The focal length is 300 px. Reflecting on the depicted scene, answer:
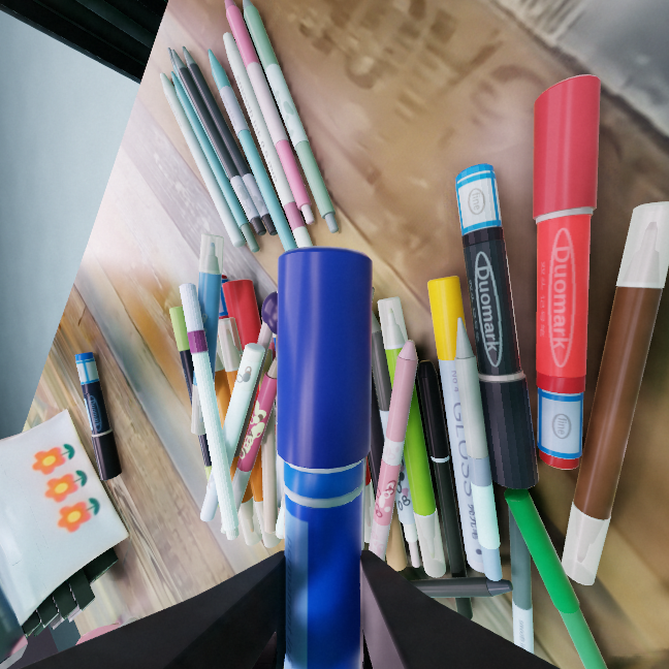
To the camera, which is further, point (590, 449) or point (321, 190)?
point (321, 190)

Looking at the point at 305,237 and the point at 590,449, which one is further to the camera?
the point at 305,237

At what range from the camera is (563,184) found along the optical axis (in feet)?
0.34

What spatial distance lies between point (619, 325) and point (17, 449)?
567 millimetres

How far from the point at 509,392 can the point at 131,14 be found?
20.36 inches

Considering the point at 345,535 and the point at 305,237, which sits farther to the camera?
the point at 305,237

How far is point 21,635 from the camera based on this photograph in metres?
0.33

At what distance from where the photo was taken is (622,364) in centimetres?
10.6

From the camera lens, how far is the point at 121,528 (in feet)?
1.23

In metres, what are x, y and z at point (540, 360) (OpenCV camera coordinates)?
(0.085, 0.010, 0.119)

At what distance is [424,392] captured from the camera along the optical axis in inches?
5.90

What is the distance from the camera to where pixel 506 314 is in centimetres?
12.0

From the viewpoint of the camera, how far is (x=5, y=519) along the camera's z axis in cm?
35.5

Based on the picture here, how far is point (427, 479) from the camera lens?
15.7 centimetres

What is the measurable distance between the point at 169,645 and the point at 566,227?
5.63 inches

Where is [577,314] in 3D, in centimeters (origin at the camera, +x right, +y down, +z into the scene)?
(9.2, -0.8, 10.8)

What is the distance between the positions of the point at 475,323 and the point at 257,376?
4.74 inches
